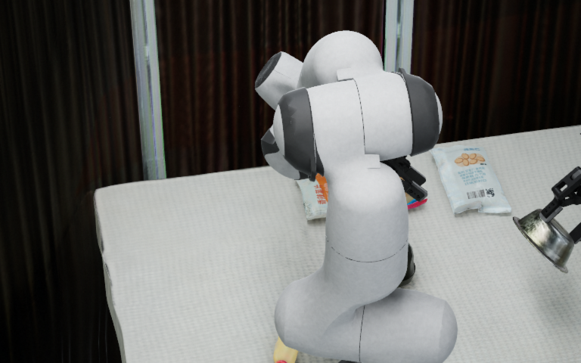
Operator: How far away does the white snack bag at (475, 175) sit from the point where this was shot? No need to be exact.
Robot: About 3.2 m
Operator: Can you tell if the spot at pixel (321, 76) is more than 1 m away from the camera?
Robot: Yes
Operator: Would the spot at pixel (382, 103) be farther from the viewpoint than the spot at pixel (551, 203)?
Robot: No
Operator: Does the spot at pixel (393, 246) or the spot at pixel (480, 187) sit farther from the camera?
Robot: The spot at pixel (480, 187)
